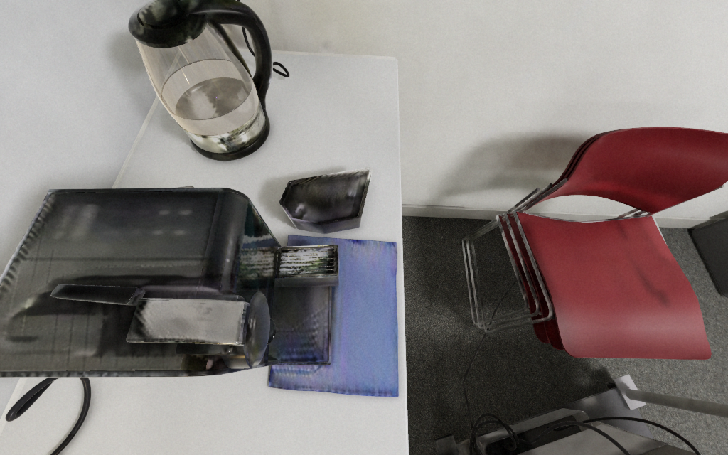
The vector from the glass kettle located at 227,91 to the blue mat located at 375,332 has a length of 48 centimetres.
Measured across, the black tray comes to 15 centimetres.
